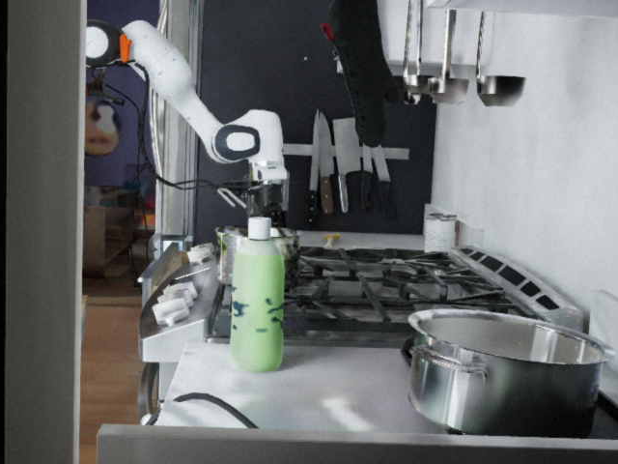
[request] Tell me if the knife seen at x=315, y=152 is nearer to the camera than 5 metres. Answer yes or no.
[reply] yes
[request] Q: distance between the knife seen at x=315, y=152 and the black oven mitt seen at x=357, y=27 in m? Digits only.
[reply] 0.80
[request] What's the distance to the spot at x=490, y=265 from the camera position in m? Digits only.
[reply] 1.78
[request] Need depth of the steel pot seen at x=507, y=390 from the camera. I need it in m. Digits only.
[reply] 0.85
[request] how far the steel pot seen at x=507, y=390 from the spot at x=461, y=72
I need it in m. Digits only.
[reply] 1.69
